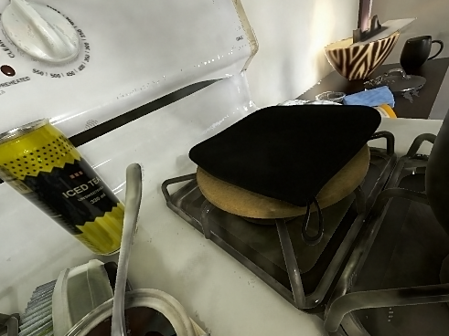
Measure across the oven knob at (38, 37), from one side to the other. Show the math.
Real span ≈ 5.3 cm
Edges: (31, 57), (49, 7)
Span in pixels = √((49 - 31)² + (57 - 7)²) = 53 px
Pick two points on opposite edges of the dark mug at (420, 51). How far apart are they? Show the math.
Real span ≈ 12.7 cm
Edges: (417, 36), (424, 63)
Span in pixels = √((424 - 417)² + (63 - 36)²) = 28 px
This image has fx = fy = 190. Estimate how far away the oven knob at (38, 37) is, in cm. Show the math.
Depth = focal length × real span / span in pixels = 190 × 5.3 / 53 = 19.0 cm
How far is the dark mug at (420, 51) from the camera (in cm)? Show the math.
Depth = focal length × real span / span in pixels = 190 × 12.7 / 28 = 86.2 cm
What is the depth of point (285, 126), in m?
0.23
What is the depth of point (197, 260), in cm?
19.1
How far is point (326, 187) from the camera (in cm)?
15.6
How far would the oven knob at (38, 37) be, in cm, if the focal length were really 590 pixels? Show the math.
Depth = focal length × real span / span in pixels = 590 × 5.3 / 53 = 59.0 cm
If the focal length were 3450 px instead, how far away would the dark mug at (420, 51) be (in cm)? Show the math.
Depth = focal length × real span / span in pixels = 3450 × 12.7 / 28 = 1564.8 cm
